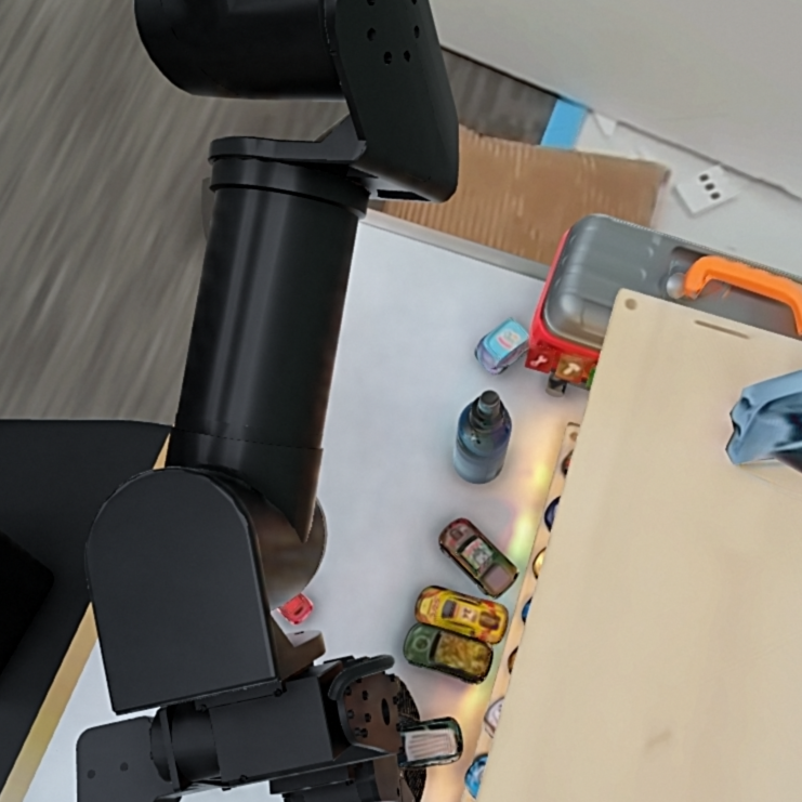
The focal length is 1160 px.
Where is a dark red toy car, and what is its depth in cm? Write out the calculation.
Location: (481, 569)
Edges: (446, 526), (508, 588)
Span in pixels = sqrt((508 - 446)**2 + (588 - 526)**2) = 88 px
Physical span ~ 6.6 cm
Distance = focal length * physical span / span in pixels = 1160 * 6.6 / 88 = 87.0 cm
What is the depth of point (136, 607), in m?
0.500
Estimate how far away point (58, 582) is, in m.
1.262
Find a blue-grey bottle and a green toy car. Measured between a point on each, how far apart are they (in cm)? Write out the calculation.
Blue-grey bottle: pixel (484, 455), depth ~ 83.4 cm
Green toy car: pixel (446, 647), depth ~ 82.4 cm
Offset across the image ~ 13.9 cm
Depth offset = 83.4 - 82.4 = 1.0 cm
Distance = sqrt(offset across the image**2 + depth offset**2) = sqrt(13.9**2 + 1.0**2) = 13.9 cm
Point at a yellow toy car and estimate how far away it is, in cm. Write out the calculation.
Location: (462, 608)
Edges: (416, 599), (506, 628)
Span in pixels = sqrt((506 - 416)**2 + (628 - 599)**2) = 95 px
Physical span ~ 6.9 cm
Distance = focal length * physical span / span in pixels = 1160 * 6.9 / 95 = 84.3 cm
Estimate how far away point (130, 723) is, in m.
0.625
